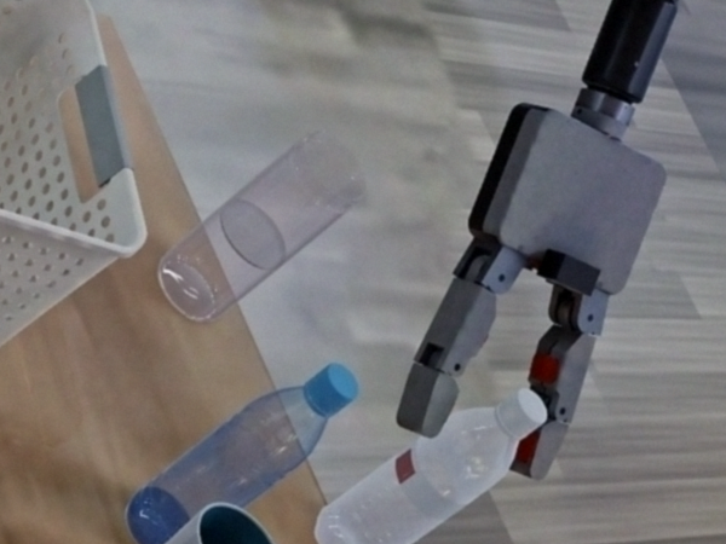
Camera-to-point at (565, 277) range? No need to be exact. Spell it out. Eight feet
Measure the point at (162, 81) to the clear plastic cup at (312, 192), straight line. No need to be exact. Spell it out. Five feet
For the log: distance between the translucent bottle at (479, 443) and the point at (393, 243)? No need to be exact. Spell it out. Six feet
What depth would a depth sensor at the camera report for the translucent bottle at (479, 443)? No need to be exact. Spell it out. Seven feet
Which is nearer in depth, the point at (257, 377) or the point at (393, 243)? The point at (257, 377)
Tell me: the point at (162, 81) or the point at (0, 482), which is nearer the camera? The point at (0, 482)
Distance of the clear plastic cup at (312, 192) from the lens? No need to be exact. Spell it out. Eight feet
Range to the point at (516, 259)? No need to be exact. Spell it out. Eight feet
